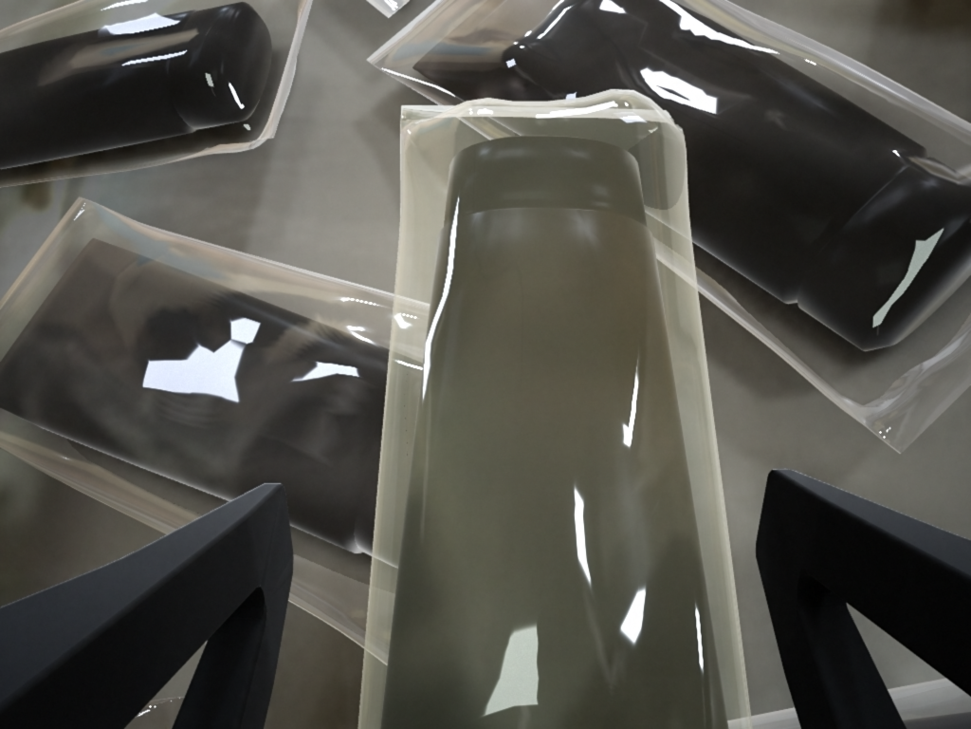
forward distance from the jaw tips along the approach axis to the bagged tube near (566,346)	0.8 in
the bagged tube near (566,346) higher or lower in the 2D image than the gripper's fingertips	higher
